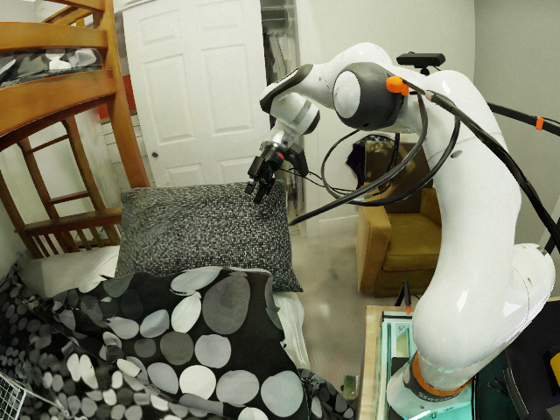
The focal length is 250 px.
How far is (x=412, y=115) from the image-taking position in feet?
0.90

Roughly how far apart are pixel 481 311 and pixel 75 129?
134.8cm

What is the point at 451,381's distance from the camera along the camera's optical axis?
0.25 metres

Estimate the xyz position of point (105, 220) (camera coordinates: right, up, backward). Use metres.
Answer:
(-0.812, -0.047, -0.979)

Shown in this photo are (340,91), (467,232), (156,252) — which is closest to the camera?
(467,232)

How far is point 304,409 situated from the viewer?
1.335 feet

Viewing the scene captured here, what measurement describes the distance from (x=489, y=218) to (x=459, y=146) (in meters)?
0.08

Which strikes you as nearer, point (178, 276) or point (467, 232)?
point (467, 232)

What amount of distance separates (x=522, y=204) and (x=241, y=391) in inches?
83.13

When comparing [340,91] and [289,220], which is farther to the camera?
[289,220]

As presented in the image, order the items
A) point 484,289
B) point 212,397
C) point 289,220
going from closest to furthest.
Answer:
point 484,289
point 212,397
point 289,220

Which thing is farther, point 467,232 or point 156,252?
point 156,252

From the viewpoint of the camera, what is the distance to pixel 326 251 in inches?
78.98

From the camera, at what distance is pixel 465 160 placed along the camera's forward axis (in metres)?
0.21

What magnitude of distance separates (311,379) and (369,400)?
0.488 ft

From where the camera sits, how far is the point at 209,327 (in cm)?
54.6

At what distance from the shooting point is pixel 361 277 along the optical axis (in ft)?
4.82

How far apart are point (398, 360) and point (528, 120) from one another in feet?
2.31

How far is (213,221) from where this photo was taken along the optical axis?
2.583 ft

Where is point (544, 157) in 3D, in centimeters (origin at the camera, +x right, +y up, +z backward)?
(178.7, 35.2, -99.8)

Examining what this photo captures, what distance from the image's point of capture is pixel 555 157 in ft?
2.97

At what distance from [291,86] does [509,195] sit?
0.48 metres

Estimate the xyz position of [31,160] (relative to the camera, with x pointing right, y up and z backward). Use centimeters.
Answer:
(-126.2, 25.1, -81.5)
